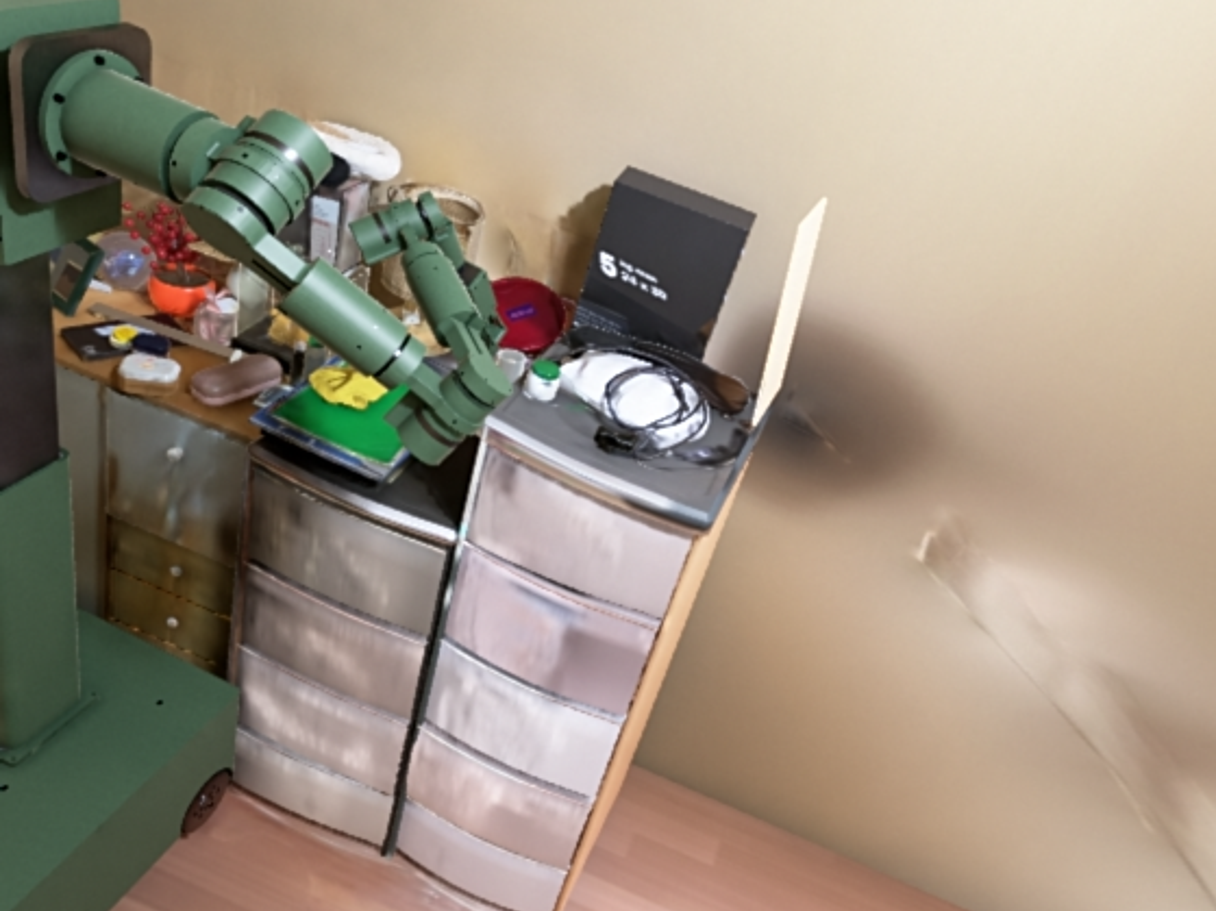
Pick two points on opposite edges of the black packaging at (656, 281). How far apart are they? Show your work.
Actual size ~ 27.0 cm
Endpoints: (638, 338), (689, 187)
Size in the image = sqrt((689 - 638)**2 + (338 - 187)**2) = 159 px
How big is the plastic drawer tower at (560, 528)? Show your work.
Actual size ~ 33.6 cm
Endpoints: (476, 491), (676, 581)
Size in the image = sqrt((676 - 476)**2 + (581 - 491)**2) = 219 px
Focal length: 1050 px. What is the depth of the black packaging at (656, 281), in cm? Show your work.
Distance = focal length * actual size / size in the image = 1050 * 27.0 / 159 = 178.3 cm
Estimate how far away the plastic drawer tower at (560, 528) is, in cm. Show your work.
Distance = focal length * actual size / size in the image = 1050 * 33.6 / 219 = 161.1 cm
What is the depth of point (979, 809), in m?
2.28
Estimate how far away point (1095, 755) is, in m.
2.14
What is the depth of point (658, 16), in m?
1.69
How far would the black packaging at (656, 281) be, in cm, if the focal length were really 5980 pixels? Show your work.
Distance = focal length * actual size / size in the image = 5980 * 27.0 / 159 = 1015.5 cm
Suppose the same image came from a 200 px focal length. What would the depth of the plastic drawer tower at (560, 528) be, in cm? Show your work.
Distance = focal length * actual size / size in the image = 200 * 33.6 / 219 = 30.7 cm
